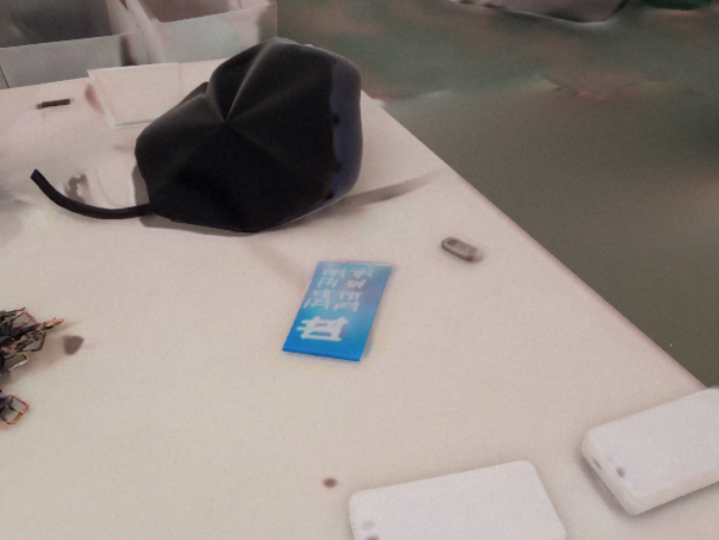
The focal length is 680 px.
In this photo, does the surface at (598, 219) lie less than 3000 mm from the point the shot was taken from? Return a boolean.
true
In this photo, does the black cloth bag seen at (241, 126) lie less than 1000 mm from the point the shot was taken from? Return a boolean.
true
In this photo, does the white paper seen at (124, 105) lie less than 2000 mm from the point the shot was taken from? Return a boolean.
true
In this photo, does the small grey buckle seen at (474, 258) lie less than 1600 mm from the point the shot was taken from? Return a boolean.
true
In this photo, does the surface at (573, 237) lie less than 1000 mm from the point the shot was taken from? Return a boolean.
false
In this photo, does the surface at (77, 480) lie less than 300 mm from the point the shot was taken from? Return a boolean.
false
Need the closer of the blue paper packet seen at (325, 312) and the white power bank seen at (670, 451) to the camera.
the white power bank
